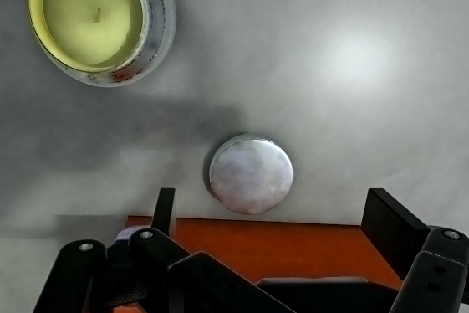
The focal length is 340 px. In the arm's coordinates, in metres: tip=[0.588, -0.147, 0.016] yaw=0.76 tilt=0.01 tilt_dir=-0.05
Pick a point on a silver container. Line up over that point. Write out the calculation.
Silver container: at (99, 24)
Spot straight below the gripper: (246, 141)
Error right in the image ≈ -0.090 m
Error up in the image ≈ 0.077 m
Image right, in the arm's axes = (cos(yaw), sin(yaw)) = (cos(0.76), sin(0.76)) = (0.725, 0.689)
Image up, in the arm's axes = (-sin(yaw), cos(yaw)) = (-0.689, 0.725)
Move = error right × image right + error up × image up = -0.090 × (0.725, 0.689) + 0.077 × (-0.689, 0.725) = (-0.118, -0.006) m
Target = tip + move = (0.588, -0.147) + (-0.118, -0.006) = (0.470, -0.153) m
Length of the move = √((-0.118)² + (-0.006)²) = 0.118 m
Already lined up (within 0.02 m)? 0.118 ≥ 0.02, so no
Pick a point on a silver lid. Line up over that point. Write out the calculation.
Silver lid: at (245, 183)
Spot straight below the gripper: (246, 141)
Error right in the image ≈ 0.001 m
Error up in the image ≈ -0.033 m
Image right, in the arm's axes = (cos(yaw), sin(yaw)) = (cos(0.76), sin(0.76)) = (0.725, 0.689)
Image up, in the arm's axes = (-sin(yaw), cos(yaw)) = (-0.689, 0.725)
Move = error right × image right + error up × image up = 0.001 × (0.725, 0.689) + (-0.033) × (-0.689, 0.725) = (0.023, -0.023) m
Target = tip + move = (0.588, -0.147) + (0.023, -0.023) = (0.611, -0.170) m
Length of the move = √(0.023² + (-0.023)²) = 0.033 m
Already lined up (within 0.02 m)? 0.033 ≥ 0.02, so no
